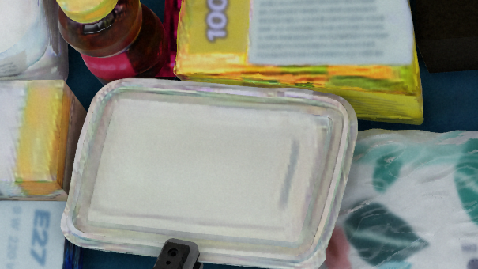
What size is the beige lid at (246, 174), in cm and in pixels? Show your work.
Physical span ≈ 17.8 cm
Endpoints: (75, 157), (345, 184)
Span in pixels = √((345 - 75)² + (184 - 157)²) = 271 px
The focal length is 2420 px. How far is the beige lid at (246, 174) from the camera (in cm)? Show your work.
Depth = focal length × physical span / span in pixels = 2420 × 17.8 / 271 = 159.0 cm
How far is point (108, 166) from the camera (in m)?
1.533
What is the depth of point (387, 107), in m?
1.531
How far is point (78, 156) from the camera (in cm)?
154.5
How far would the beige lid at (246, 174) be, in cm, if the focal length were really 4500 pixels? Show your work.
Depth = focal length × physical span / span in pixels = 4500 × 17.8 / 271 = 295.6 cm
